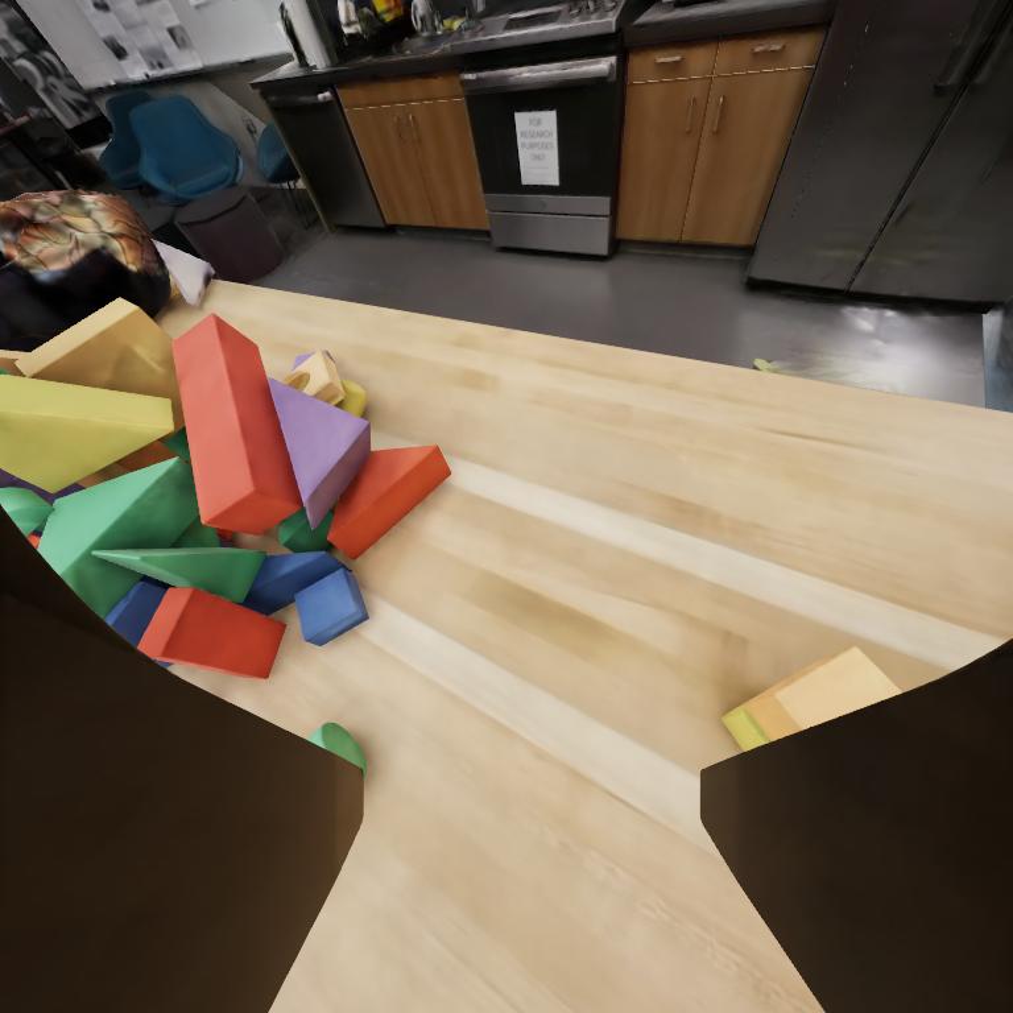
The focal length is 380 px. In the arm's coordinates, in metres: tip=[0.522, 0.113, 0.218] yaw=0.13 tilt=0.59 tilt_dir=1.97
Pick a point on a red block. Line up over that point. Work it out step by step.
Red block: pixel (232, 633)
Where the gripper would land: (564, 764)
Gap right in the picture ≈ -0.196 m
Gap up in the picture ≈ 0.068 m
Picture right, in the arm's axes = (cos(yaw), sin(yaw)) = (cos(0.13), sin(0.13)) = (0.992, 0.130)
Picture up, in the arm's axes = (-sin(yaw), cos(yaw)) = (-0.130, 0.992)
Move = gap right × picture right + gap up × picture up = -0.196 × (0.992, 0.130) + 0.068 × (-0.130, 0.992) = (-0.203, 0.042) m
Target = tip + move = (0.522, 0.113) + (-0.203, 0.042) = (0.319, 0.155) m
Length of the move = √((-0.203)² + 0.042²) = 0.207 m
Lined up before moving (within 0.02 m)? 0.207 ≥ 0.02, so no
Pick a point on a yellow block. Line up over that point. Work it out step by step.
Yellow block: pixel (56, 455)
Where the gripper would land: (564, 764)
Gap right in the picture ≈ -0.264 m
Gap up in the picture ≈ 0.147 m
Picture right, in the arm's axes = (cos(yaw), sin(yaw)) = (cos(0.13), sin(0.13)) = (0.992, 0.130)
Picture up, in the arm's axes = (-sin(yaw), cos(yaw)) = (-0.130, 0.992)
Move = gap right × picture right + gap up × picture up = -0.264 × (0.992, 0.130) + 0.147 × (-0.130, 0.992) = (-0.281, 0.112) m
Target = tip + move = (0.522, 0.113) + (-0.281, 0.112) = (0.241, 0.225) m
Length of the move = √((-0.281)² + 0.112²) = 0.302 m
Lined up before moving (within 0.02 m)? 0.302 ≥ 0.02, so no
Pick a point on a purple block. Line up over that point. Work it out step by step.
Purple block: pixel (313, 453)
Where the gripper would land: (564, 764)
Gap right in the picture ≈ -0.143 m
Gap up in the picture ≈ 0.170 m
Picture right, in the arm's axes = (cos(yaw), sin(yaw)) = (cos(0.13), sin(0.13)) = (0.992, 0.130)
Picture up, in the arm's axes = (-sin(yaw), cos(yaw)) = (-0.130, 0.992)
Move = gap right × picture right + gap up × picture up = -0.143 × (0.992, 0.130) + 0.170 × (-0.130, 0.992) = (-0.164, 0.150) m
Target = tip + move = (0.522, 0.113) + (-0.164, 0.150) = (0.358, 0.263) m
Length of the move = √((-0.164)² + 0.150²) = 0.222 m
Lined up before moving (within 0.02 m)? 0.222 ≥ 0.02, so no
